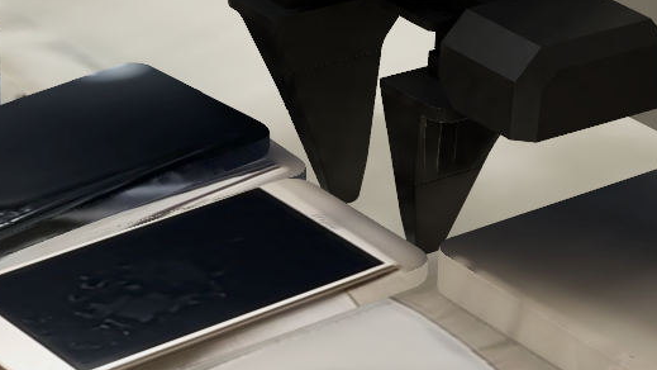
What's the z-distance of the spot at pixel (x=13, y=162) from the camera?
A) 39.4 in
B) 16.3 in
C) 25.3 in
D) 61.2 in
A)
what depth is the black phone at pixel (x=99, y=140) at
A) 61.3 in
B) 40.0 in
B)
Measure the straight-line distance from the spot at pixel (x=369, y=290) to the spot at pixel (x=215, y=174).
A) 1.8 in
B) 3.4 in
B)
